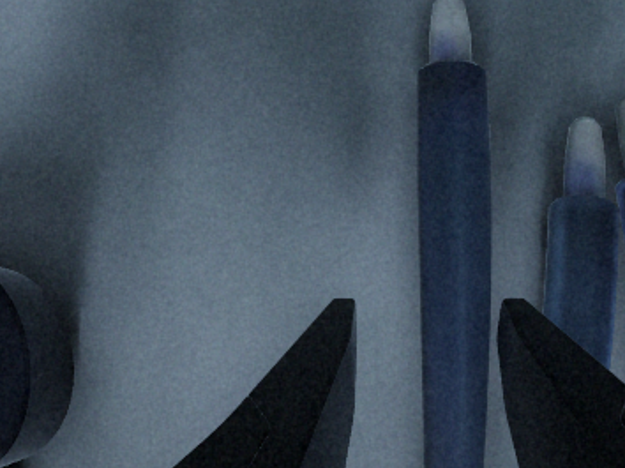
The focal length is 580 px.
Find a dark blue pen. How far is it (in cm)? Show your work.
Position in the image: (454, 320)
Opposite edges: (418, 263), (490, 263)
Size in the image = 490 - 418 = 72 px
Actual size ≈ 1.5 cm
Depth = focal length * actual size / size in the image = 580 * 1.5 / 72 = 12.1 cm
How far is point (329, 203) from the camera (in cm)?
13.3
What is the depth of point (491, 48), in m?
0.14
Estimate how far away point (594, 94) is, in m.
0.14
